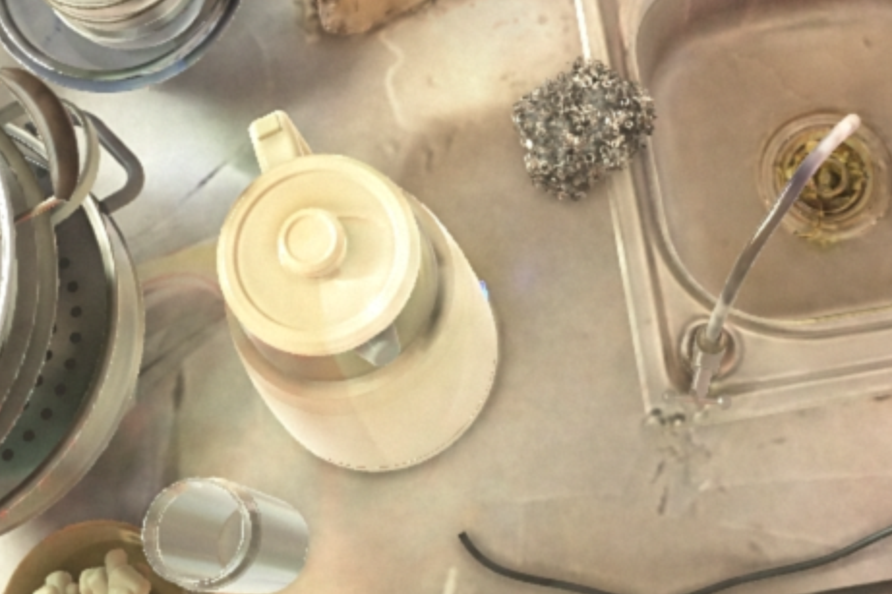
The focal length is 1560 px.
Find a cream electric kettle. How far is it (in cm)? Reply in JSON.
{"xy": [386, 368], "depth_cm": 88.3}
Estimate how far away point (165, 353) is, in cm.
107.2
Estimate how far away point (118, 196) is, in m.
0.95
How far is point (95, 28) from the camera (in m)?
1.06
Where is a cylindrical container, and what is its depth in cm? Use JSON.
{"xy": [194, 521], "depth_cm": 96.5}
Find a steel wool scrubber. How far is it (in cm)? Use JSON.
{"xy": [565, 122], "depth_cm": 107.1}
